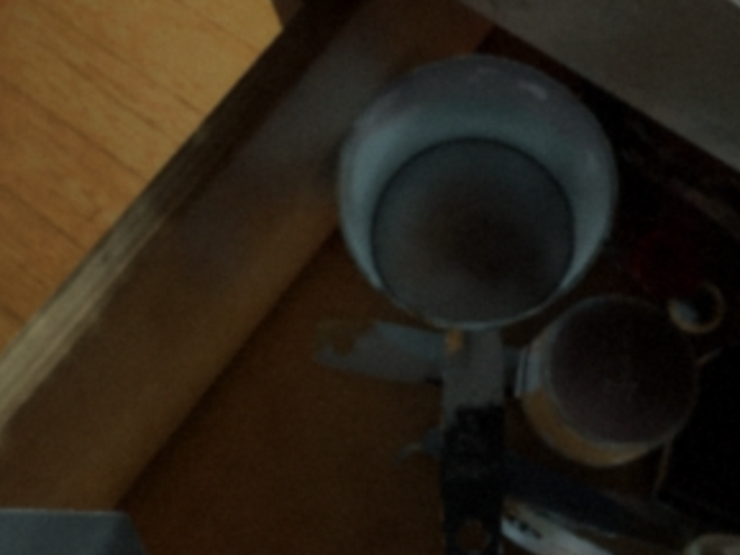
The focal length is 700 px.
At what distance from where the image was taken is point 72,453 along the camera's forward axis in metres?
0.19

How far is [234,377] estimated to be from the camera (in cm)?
24.6

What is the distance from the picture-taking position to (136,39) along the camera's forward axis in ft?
3.95

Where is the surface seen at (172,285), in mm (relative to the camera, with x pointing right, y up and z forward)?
(-49, -2, 183)

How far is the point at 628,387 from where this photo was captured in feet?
0.63

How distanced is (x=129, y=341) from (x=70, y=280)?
0.02 meters

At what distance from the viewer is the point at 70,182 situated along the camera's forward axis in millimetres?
1144

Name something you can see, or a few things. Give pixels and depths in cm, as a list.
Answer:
- upturned steel measuring cup (613, 367): 19.5 cm
- large steel measuring cup (444, 152): 25.8 cm

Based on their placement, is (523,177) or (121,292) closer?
(121,292)

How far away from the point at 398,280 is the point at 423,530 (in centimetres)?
8.5

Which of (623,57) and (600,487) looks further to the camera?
(600,487)

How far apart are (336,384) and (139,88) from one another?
1058 millimetres

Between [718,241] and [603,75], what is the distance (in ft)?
0.47

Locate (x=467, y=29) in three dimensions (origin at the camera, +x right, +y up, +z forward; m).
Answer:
(0.036, 0.090, 0.250)

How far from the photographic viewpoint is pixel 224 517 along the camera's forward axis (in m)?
0.23

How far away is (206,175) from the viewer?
169 millimetres

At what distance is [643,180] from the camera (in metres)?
0.24

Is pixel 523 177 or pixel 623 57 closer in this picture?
pixel 623 57
